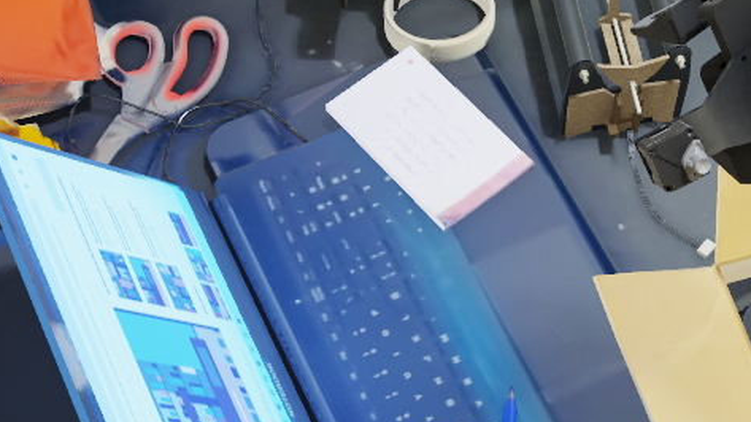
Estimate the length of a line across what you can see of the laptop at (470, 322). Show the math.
Physical span ≈ 24.0 cm
Edges: (308, 401), (607, 257)
Span in pixels = √((607 − 308)² + (401 − 257)²) = 332 px
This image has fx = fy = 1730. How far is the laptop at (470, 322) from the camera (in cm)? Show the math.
Depth = focal length × physical span ÷ span in pixels = 1730 × 24.0 ÷ 332 = 125.1 cm
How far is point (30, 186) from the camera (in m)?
1.112
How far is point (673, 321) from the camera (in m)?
1.083
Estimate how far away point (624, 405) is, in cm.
118.6
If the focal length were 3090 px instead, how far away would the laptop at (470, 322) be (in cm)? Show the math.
Depth = focal length × physical span ÷ span in pixels = 3090 × 24.0 ÷ 332 = 223.4 cm
